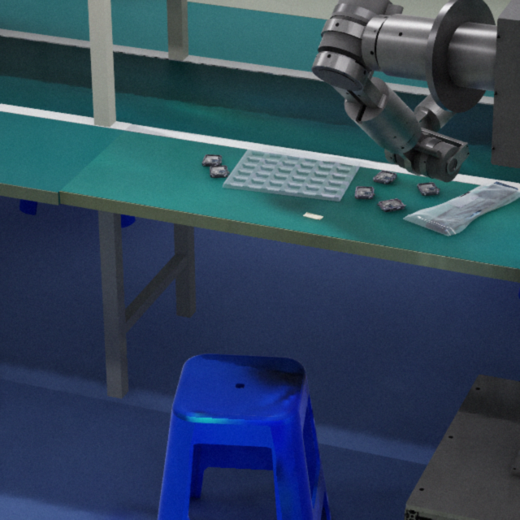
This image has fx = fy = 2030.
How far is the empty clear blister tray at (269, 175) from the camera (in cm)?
463.3
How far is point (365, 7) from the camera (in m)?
3.896
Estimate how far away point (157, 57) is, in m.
5.129
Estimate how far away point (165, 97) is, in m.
4.904
